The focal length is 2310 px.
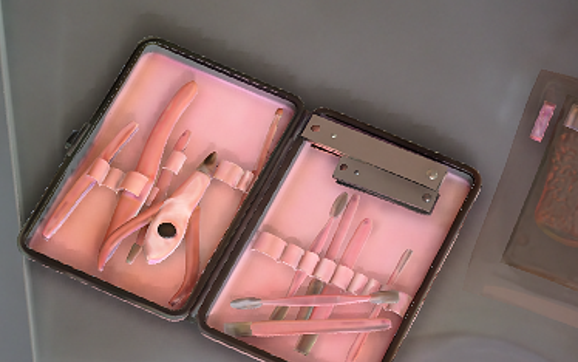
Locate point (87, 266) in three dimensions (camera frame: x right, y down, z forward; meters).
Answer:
(-0.105, 0.045, 1.209)

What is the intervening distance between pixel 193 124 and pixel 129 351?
139 mm

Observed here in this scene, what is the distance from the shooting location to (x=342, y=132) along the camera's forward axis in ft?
4.07

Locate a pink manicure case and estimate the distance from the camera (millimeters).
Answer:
[275,240], 1213 millimeters

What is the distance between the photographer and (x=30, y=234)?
1214mm

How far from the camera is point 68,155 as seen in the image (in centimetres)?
123.4

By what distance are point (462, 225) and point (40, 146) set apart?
23.1 centimetres

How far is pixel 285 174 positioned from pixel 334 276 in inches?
2.55

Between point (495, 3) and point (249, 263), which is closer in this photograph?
point (249, 263)

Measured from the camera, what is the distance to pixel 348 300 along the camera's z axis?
1.19 m

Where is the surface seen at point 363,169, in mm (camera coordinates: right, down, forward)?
(40, -6, 1230)

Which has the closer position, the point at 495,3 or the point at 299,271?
the point at 299,271

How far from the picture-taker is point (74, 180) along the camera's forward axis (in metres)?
1.24

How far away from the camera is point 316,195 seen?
48.52 inches

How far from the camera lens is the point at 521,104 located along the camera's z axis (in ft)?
4.16

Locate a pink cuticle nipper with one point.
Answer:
(175,225)

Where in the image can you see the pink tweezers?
[76, 189]

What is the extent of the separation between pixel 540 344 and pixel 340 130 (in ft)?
0.52

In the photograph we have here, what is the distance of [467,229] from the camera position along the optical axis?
1227mm
